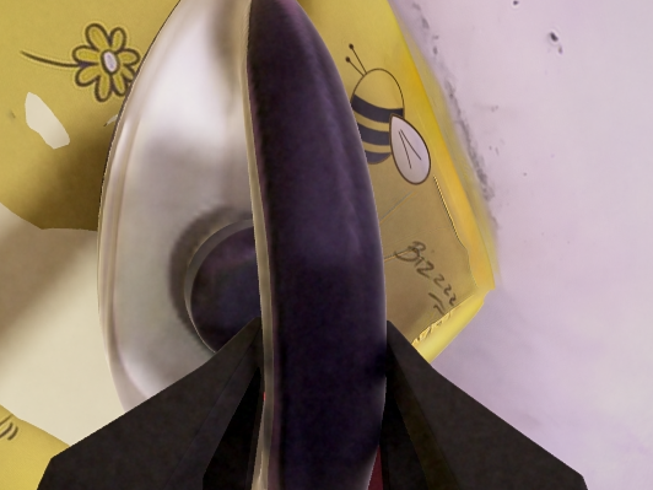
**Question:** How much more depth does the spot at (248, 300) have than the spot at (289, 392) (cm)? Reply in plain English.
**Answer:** 4.4 centimetres.

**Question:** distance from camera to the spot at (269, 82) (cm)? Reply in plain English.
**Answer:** Depth: 9.6 centimetres.

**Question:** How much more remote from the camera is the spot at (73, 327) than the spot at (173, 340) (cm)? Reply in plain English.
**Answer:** Roughly 6.9 centimetres farther from the camera.

